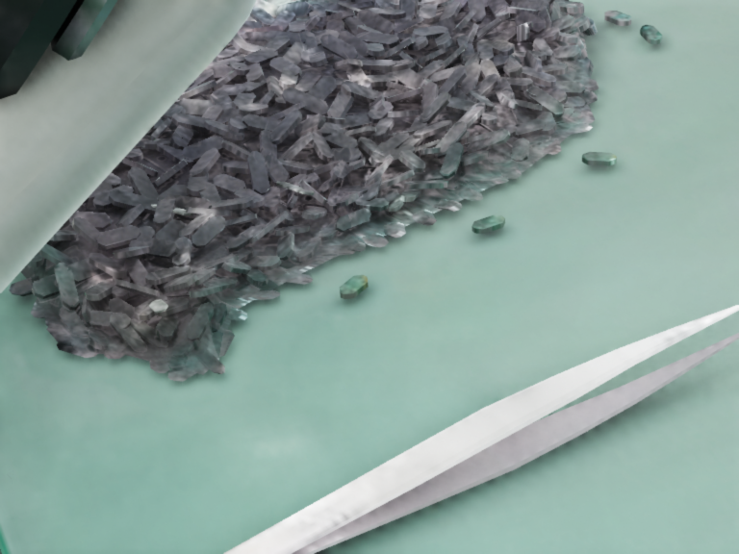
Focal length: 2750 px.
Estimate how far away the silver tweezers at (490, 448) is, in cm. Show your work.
Actual span ≈ 1.2 cm
Edge pixels: (473, 413), (503, 474)
Span in the image = sqrt((503 - 473)^2 + (474 - 413)^2) = 68 px
Distance = focal length * actual span / span in the image = 2750 * 1.2 / 68 = 48.5 cm
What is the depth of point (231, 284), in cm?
52.3
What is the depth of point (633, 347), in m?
0.484
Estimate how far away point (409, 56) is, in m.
0.590
